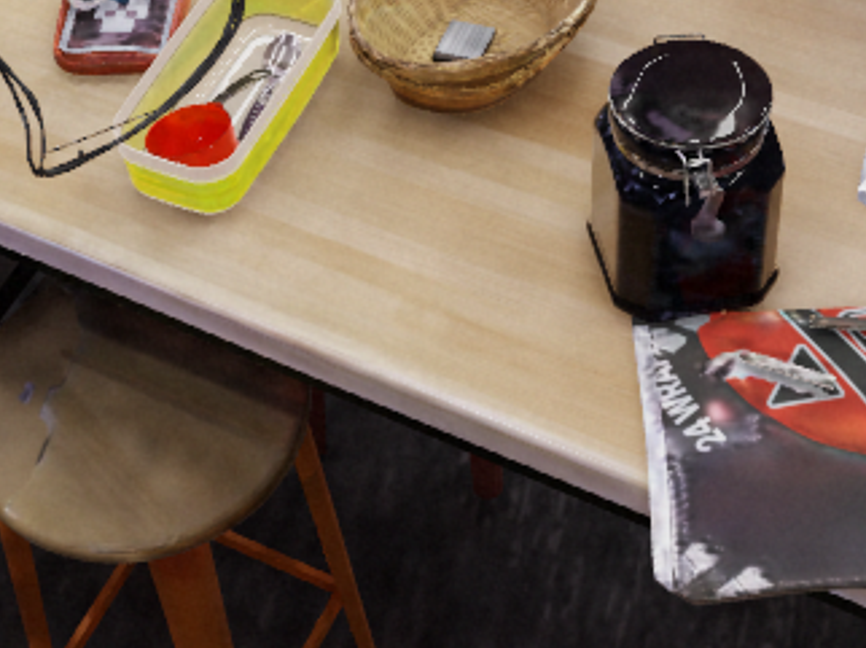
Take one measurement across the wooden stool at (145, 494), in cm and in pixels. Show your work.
Physical size ≈ 32.7 cm
Edge pixels: (0, 531), (316, 452)
Apparent size = √((316 − 0)² + (531 − 452)²) = 326 px
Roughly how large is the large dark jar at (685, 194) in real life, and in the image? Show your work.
Physical size ≈ 20.9 cm
Edge pixels: (679, 319), (694, 35)
Apparent size = √((694 − 679)² + (319 − 35)²) = 284 px
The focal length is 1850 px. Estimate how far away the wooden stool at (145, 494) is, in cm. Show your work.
Distance from the camera = focal length × physical size / apparent size = 1850 × 32.7 / 326 = 185.6 cm
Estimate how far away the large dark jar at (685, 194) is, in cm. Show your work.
Distance from the camera = focal length × physical size / apparent size = 1850 × 20.9 / 284 = 136.1 cm
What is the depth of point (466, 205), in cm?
145.7
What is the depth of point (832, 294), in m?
1.350
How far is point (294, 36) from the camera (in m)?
1.591
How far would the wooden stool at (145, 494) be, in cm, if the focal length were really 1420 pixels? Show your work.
Distance from the camera = focal length × physical size / apparent size = 1420 × 32.7 / 326 = 142.4 cm
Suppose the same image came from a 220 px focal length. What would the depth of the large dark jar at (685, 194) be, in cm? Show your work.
Distance from the camera = focal length × physical size / apparent size = 220 × 20.9 / 284 = 16.2 cm
